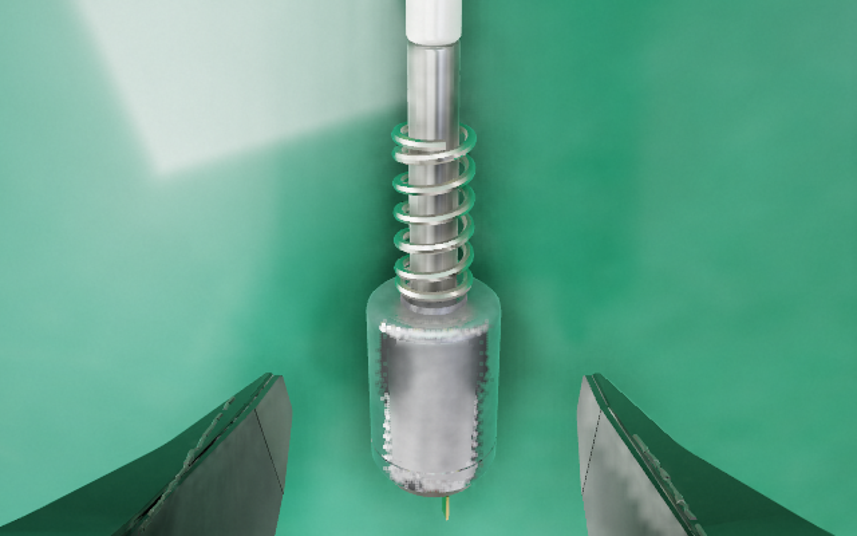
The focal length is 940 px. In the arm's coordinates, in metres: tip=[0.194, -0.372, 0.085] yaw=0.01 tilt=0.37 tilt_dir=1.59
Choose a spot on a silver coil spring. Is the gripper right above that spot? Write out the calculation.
Silver coil spring: pixel (403, 180)
Where the gripper would land: (433, 313)
Gap right in the picture: about -0.003 m
Gap up in the picture: about 0.028 m
Picture right, in the arm's axes = (cos(yaw), sin(yaw)) = (cos(0.01), sin(0.01)) = (1.000, 0.010)
Picture up, in the arm's axes = (-sin(yaw), cos(yaw)) = (-0.010, 1.000)
Move = gap right * picture right + gap up * picture up = -0.003 * (1.000, 0.010) + 0.028 * (-0.010, 1.000) = (-0.003, 0.028) m
Goal = tip + move = (0.194, -0.372) + (-0.003, 0.028) = (0.191, -0.344) m
Distance to move = sqrt((-0.003)^2 + 0.028^2) = 0.028 m
Lined up (within 0.02 m)? 0.028 >= 0.02, so no
